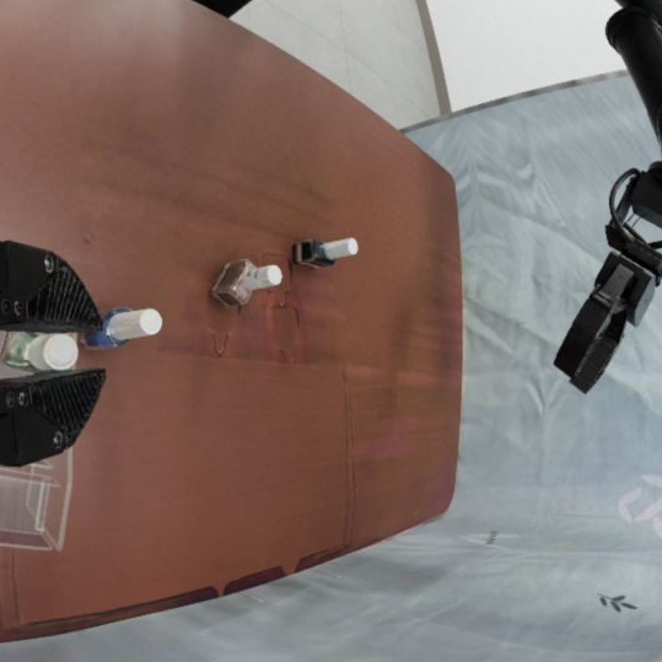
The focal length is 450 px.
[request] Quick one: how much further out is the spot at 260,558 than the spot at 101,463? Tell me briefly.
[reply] That's about 11.5 cm.
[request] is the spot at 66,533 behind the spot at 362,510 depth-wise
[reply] Nope
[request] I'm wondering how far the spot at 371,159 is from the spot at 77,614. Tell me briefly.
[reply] approx 61.2 cm
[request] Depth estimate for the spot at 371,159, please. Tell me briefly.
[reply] The depth is 58.9 cm.
